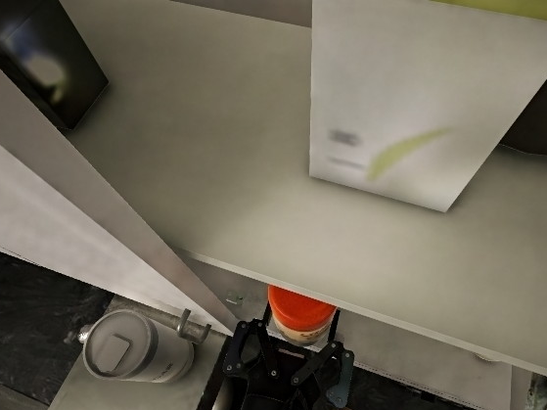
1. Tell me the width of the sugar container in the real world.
About 8.7 centimetres.
